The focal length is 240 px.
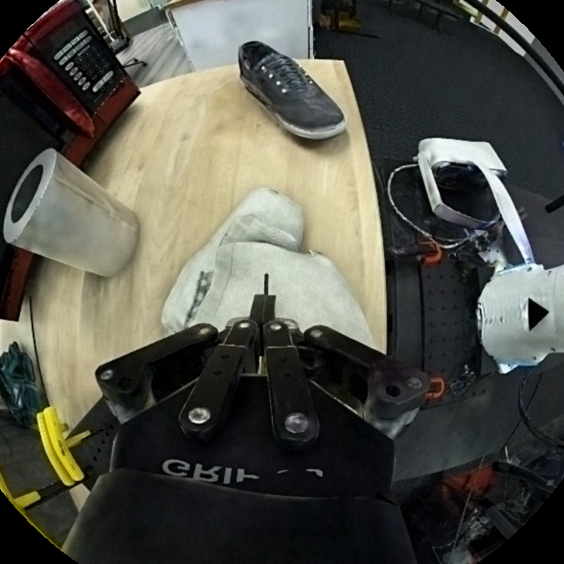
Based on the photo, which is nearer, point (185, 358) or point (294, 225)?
point (185, 358)

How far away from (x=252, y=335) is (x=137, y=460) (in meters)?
0.067

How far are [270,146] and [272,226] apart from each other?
0.484 feet

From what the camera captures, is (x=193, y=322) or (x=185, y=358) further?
(x=193, y=322)

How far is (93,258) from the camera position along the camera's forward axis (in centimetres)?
21.0

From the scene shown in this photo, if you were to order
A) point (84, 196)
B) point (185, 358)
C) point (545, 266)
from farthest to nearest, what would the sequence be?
1. point (545, 266)
2. point (84, 196)
3. point (185, 358)

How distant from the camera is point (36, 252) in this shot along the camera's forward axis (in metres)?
0.148

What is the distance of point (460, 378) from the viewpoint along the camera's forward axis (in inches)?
11.83

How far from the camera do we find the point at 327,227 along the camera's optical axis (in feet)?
0.836

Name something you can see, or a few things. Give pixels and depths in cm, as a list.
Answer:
- dark grey shoe (325,121): 23.4 cm
- silver metal cylinder (66,218): 15.3 cm
- headset (487,177): 24.9 cm
- teal bag (19,366): 22.8 cm

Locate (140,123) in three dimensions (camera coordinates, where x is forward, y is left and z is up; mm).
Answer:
(318, 257, 287)

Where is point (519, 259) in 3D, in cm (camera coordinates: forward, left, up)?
(32.2, -48.5, 4.0)

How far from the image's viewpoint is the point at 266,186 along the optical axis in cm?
26.9

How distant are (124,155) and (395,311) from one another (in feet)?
1.671

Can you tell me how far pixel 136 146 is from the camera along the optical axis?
306mm

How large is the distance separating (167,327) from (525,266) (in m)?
0.465

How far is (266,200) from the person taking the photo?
0.222 metres

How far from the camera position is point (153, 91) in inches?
13.28
